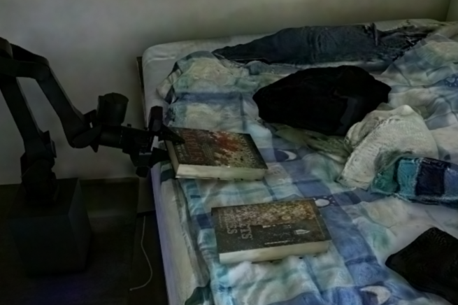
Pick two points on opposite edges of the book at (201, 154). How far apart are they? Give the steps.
True size ≈ 25.3 cm
Opposite edges: (167, 151), (264, 160)
Apparent size = √((264 - 167)² + (160 - 151)²) = 97 px
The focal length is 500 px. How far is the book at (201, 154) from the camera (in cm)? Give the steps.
Depth = focal length · true size / apparent size = 500 · 25.3 / 97 = 130.4 cm
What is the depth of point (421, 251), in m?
1.105
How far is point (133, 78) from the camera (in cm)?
214.0
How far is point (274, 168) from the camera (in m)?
1.387
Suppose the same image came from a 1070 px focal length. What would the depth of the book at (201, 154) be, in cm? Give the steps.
Depth = focal length · true size / apparent size = 1070 · 25.3 / 97 = 279.1 cm
